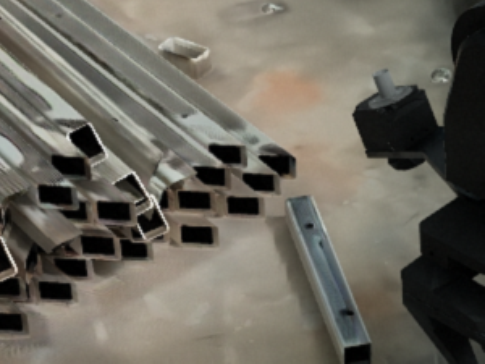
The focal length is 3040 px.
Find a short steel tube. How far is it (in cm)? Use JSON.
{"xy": [338, 306], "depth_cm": 151.2}
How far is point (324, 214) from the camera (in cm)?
160.2
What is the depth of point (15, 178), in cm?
152.2
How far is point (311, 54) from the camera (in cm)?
172.9
